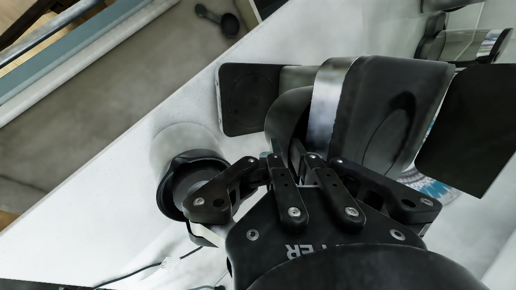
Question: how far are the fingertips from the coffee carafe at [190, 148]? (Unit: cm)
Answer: About 18 cm from the coffee carafe at [190, 148].

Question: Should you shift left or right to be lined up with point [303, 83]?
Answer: My answer: right.

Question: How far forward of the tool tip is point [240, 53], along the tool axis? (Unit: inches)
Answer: About 12 in along the axis.

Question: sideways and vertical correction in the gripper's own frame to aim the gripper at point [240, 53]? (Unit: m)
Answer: Move the gripper 0.06 m left and 0.11 m up.

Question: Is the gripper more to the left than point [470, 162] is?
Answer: yes

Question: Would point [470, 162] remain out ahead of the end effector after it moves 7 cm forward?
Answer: no

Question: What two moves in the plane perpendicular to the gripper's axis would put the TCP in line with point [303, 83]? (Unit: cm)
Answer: To center point [303, 83] on the tool axis, the gripper moves 8 cm right and 4 cm up.

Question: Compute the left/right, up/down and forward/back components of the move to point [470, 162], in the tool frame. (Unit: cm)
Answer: The TCP reaches point [470, 162] after a tool-frame translation of 27 cm right, 5 cm down and 4 cm forward.

